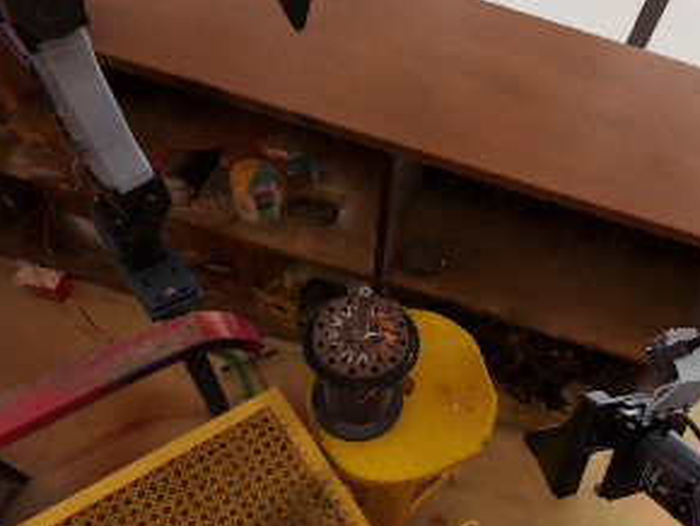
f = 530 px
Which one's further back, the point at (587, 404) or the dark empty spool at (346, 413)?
the dark empty spool at (346, 413)
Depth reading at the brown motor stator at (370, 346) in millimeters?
702 mm
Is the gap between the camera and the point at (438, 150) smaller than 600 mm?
nope
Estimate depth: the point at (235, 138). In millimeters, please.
1324 mm
